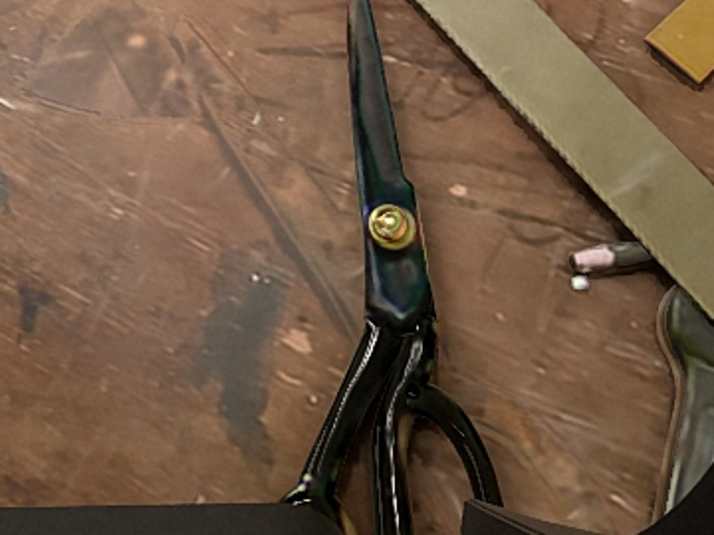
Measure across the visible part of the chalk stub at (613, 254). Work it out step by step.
Actual size ~ 2.8 cm
Opposite edges: (569, 262), (645, 249)
Apparent size = sqrt((645 - 569)**2 + (262 - 249)**2) = 77 px
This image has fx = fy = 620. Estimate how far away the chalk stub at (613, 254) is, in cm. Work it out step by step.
Distance = focal length * actual size / apparent size = 620 * 2.8 / 77 = 22.5 cm
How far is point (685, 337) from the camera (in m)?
0.22
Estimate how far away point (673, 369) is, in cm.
22.2
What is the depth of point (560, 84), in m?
0.25
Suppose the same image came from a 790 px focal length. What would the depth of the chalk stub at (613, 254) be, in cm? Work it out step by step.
Distance = focal length * actual size / apparent size = 790 * 2.8 / 77 = 28.7 cm
